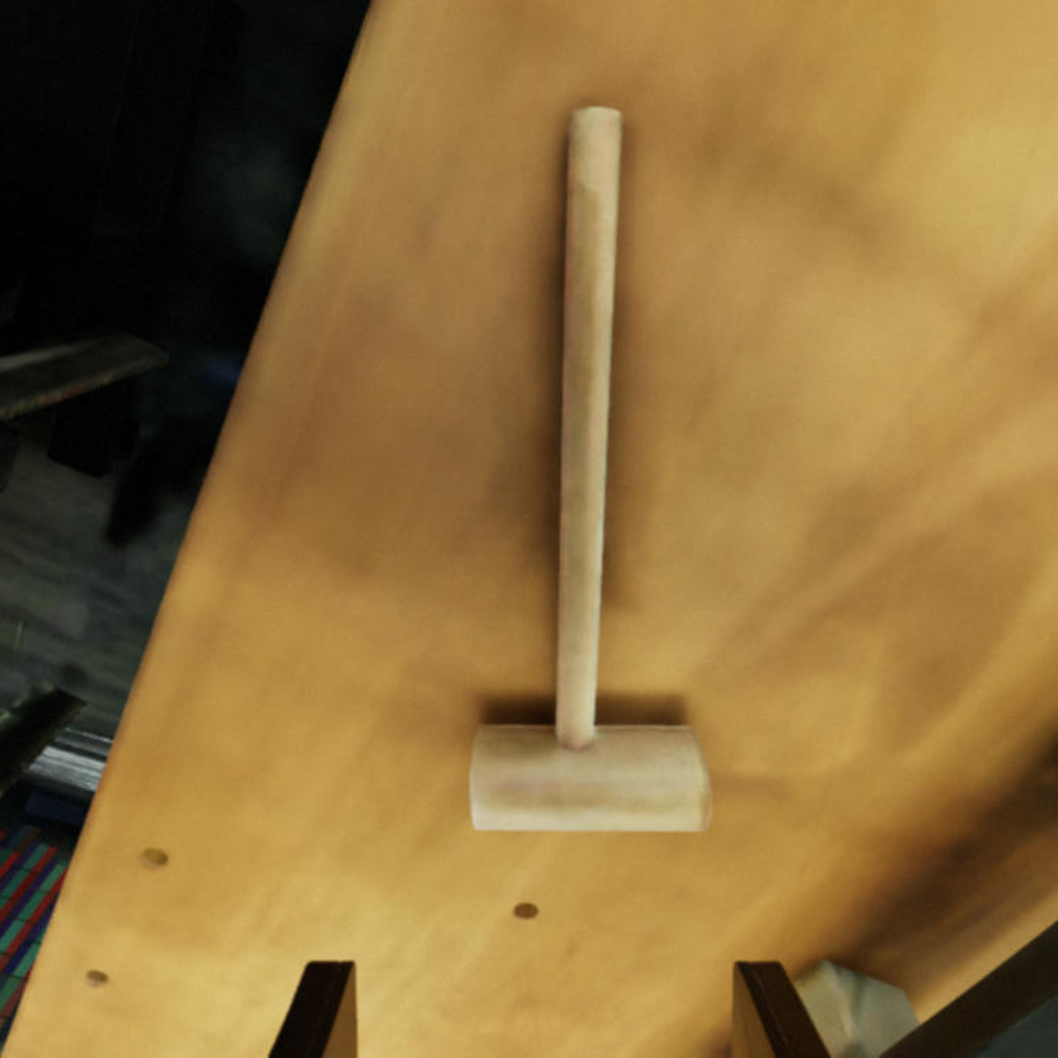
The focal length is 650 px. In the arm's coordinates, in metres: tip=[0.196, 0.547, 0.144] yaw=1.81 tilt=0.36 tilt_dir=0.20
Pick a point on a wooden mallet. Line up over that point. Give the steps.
Wooden mallet: pixel (531, 787)
Where the gripper would land: (544, 647)
Error right in the picture: about -0.004 m
Error up in the picture: about -0.024 m
Picture right, in the arm's axes = (cos(yaw), sin(yaw)) = (cos(1.81), sin(1.81)) = (-0.237, 0.972)
Picture up, in the arm's axes = (-sin(yaw), cos(yaw)) = (-0.972, -0.237)
Move = error right * picture right + error up * picture up = -0.004 * (-0.237, 0.972) + (-0.024) * (-0.972, -0.237) = (0.024, 0.002) m
Target = tip + move = (0.196, 0.547) + (0.024, 0.002) = (0.220, 0.549) m
Distance to move = sqrt(0.024^2 + 0.002^2) = 0.024 m
Lined up already (within 0.02 m)? 0.024 >= 0.02, so no
